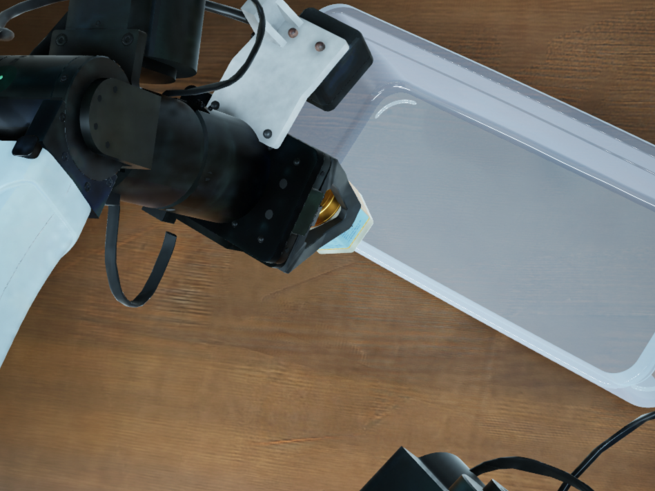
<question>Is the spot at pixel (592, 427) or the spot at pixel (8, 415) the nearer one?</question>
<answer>the spot at pixel (592, 427)</answer>
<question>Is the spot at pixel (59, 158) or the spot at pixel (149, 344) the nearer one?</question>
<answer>the spot at pixel (59, 158)</answer>
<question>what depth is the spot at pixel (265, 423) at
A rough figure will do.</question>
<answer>118 cm</answer>
